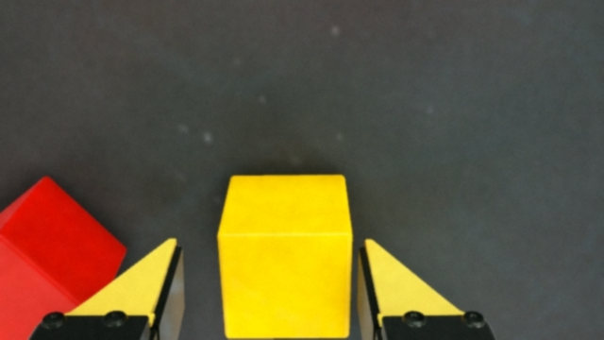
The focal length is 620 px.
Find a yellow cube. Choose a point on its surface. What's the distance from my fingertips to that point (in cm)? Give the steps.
Where the fingertips would meet: at (274, 275), depth ≈ 15.3 cm
Yellow cube: at (271, 245), depth ≈ 13.8 cm
Forward = object depth - fingertip depth = 13.8 - 15.3 = -1.5 cm
Right of the fingertips ≈ 0.0 cm
Down from the fingertips ≈ -0.9 cm
Straight-line distance = √(forward² + right² + down²) = √((-1.5)² + 0.0² + (-0.9)²) = 1.7 cm
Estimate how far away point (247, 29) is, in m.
0.15
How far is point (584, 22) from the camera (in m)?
0.15
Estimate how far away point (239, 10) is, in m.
0.14
